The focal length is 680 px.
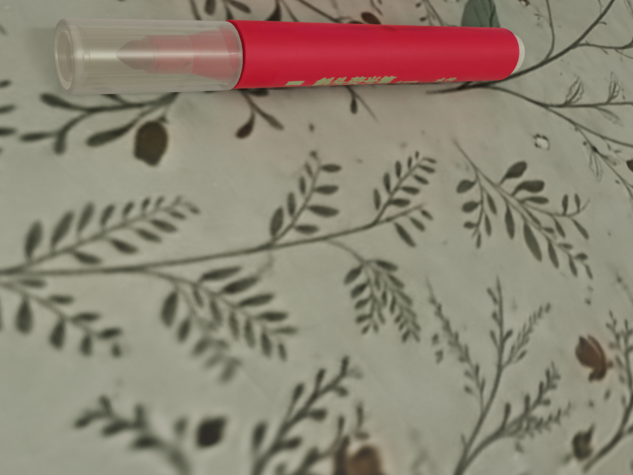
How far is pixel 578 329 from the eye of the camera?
18.6cm

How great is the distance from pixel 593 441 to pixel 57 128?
0.482ft

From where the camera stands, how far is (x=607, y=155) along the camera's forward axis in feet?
0.742

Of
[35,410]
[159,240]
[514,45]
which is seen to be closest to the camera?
[35,410]

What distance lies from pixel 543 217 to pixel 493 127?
0.098ft

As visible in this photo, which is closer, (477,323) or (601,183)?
(477,323)

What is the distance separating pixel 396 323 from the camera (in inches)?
6.16

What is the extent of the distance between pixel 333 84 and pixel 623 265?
0.107 m

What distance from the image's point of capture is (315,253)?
0.153 meters

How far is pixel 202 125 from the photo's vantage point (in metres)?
0.151

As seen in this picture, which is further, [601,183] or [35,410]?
[601,183]

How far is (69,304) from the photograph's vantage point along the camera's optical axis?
0.121 meters

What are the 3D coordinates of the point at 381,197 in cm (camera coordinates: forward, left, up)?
(16.9, -1.6, 1.0)

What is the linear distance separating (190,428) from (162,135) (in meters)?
0.062

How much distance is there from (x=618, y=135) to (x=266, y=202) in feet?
0.470

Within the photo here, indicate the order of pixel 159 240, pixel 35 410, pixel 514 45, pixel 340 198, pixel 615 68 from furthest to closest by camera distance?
pixel 615 68 → pixel 514 45 → pixel 340 198 → pixel 159 240 → pixel 35 410

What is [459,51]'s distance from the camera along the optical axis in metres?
0.184

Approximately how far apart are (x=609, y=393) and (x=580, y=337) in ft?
0.052

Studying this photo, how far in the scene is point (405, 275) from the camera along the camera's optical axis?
0.535ft

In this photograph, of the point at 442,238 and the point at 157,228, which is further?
the point at 442,238

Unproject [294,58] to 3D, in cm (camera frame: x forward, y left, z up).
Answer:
(15.4, 0.5, 4.1)

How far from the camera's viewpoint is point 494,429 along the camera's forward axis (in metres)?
0.159

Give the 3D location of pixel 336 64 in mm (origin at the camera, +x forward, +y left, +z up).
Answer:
(161, -5, 41)
